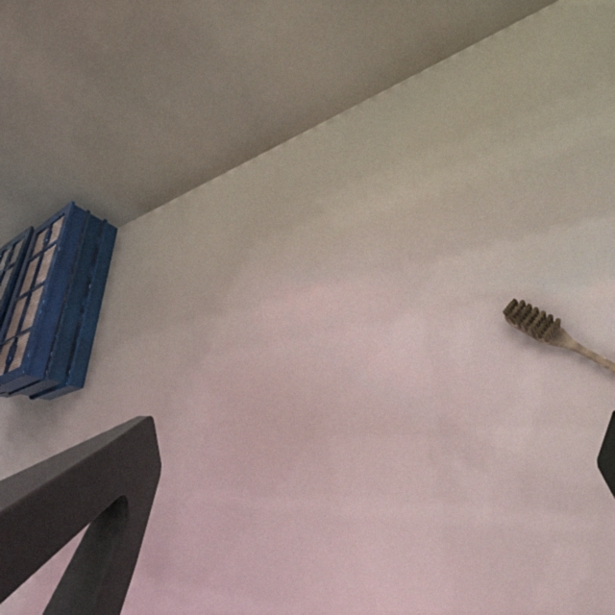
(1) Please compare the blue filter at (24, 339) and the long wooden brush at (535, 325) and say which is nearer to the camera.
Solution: The long wooden brush.
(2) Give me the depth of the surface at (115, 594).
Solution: ~6.4 centimeters.
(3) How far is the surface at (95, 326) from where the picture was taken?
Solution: ~42.8 centimeters.
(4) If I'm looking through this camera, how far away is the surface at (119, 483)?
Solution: ~6.5 centimeters.
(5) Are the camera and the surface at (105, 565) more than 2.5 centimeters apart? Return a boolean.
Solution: True
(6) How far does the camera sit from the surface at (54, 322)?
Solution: ~39.3 centimeters.
